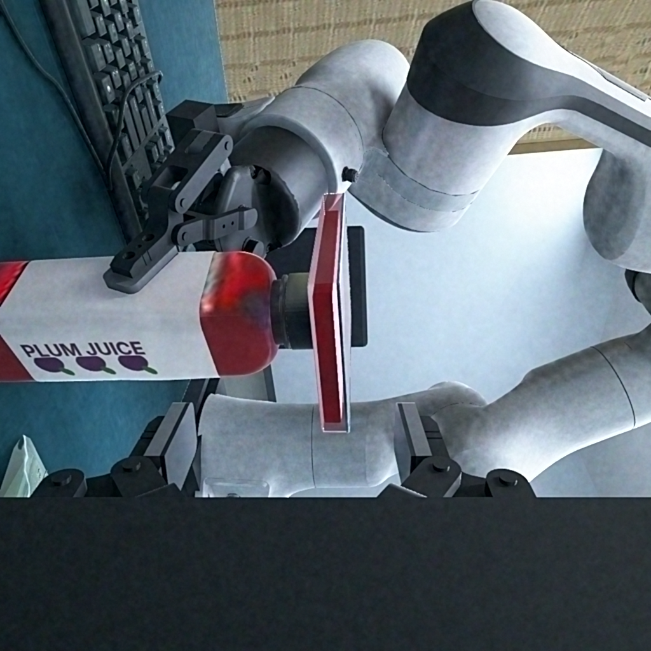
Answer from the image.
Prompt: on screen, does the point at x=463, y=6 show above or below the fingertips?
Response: Above

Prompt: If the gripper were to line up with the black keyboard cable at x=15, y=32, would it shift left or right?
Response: Left

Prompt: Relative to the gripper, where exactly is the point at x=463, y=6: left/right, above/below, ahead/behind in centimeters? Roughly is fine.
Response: Right by 10 centimetres, up by 18 centimetres, forward by 23 centimetres

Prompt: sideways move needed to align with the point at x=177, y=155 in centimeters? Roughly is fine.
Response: Left by 7 centimetres

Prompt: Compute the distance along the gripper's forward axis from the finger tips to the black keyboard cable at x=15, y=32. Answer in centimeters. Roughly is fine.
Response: About 20 centimetres

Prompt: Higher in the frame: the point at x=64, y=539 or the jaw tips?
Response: The jaw tips

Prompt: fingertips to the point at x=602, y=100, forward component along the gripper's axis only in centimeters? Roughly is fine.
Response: About 23 centimetres

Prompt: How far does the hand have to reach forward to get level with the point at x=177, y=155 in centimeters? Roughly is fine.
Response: About 14 centimetres

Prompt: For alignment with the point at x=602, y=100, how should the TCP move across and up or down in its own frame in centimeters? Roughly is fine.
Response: Right by 21 centimetres, up by 12 centimetres

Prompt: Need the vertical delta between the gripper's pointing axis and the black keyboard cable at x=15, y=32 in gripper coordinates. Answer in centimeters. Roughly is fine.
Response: Up by 16 centimetres

